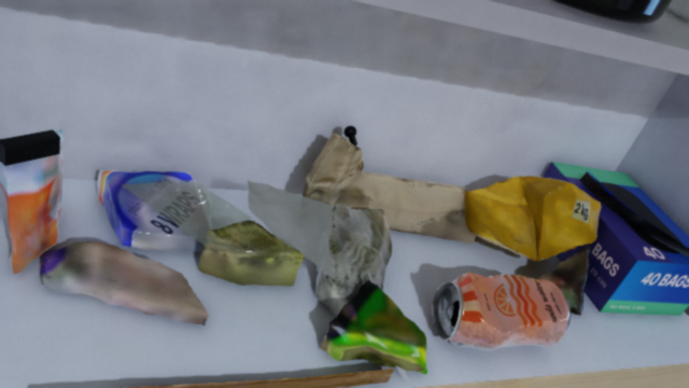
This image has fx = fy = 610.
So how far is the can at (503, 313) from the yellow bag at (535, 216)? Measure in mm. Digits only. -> 165
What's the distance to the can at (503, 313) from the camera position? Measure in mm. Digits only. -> 563
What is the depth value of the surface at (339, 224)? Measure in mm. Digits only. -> 594
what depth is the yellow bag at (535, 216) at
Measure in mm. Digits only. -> 687
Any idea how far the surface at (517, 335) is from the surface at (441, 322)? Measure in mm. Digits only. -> 69
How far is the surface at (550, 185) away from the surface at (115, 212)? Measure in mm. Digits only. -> 452
